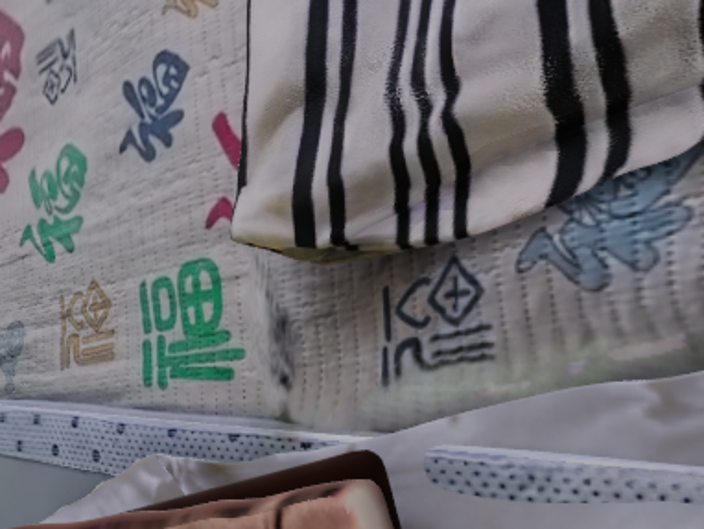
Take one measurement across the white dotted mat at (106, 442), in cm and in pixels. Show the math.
Real size ≈ 4.3 cm
Edge pixels: (103, 473), (109, 415)
Apparent size = √((109 - 103)² + (473 - 415)²) = 58 px
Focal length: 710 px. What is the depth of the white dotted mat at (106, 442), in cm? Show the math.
Depth = focal length · real size / apparent size = 710 · 4.3 / 58 = 52.6 cm
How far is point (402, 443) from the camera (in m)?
0.348
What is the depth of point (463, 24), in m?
0.319
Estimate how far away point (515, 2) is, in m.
0.304
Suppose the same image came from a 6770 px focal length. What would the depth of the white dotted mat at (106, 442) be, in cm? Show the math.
Depth = focal length · real size / apparent size = 6770 · 4.3 / 58 = 501.9 cm
